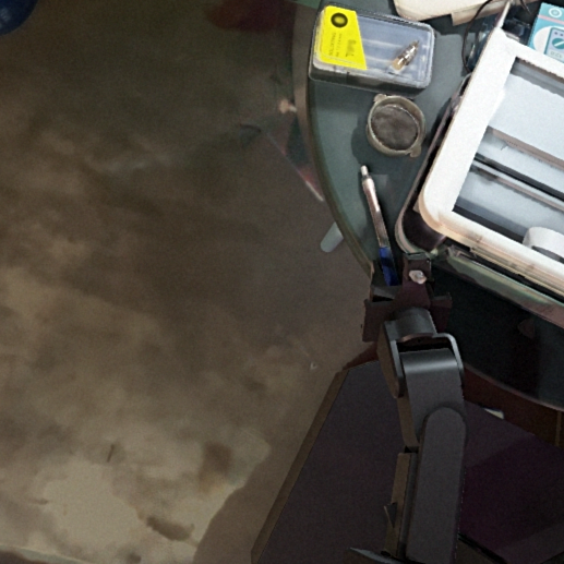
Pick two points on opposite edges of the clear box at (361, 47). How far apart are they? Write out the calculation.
Physical size ≈ 17.1 cm
Edges: (312, 38), (433, 61)
Size in the image = √((433 - 312)² + (61 - 38)²) = 123 px
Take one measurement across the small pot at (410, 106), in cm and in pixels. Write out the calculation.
Physical size ≈ 8.4 cm
Edges: (393, 158), (400, 96)
Size in the image = √((400 - 393)² + (158 - 96)²) = 62 px
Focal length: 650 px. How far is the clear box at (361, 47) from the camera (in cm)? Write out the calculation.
Depth = focal length × physical size / size in the image = 650 × 17.1 / 123 = 90.4 cm
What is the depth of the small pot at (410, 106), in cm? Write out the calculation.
Depth = focal length × physical size / size in the image = 650 × 8.4 / 62 = 88.1 cm
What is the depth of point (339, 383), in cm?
151.4
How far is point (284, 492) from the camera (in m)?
1.52
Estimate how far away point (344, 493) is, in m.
1.42
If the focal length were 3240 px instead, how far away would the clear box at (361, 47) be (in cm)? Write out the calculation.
Depth = focal length × physical size / size in the image = 3240 × 17.1 / 123 = 450.4 cm
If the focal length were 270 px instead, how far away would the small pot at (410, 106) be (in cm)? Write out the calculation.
Depth = focal length × physical size / size in the image = 270 × 8.4 / 62 = 36.6 cm
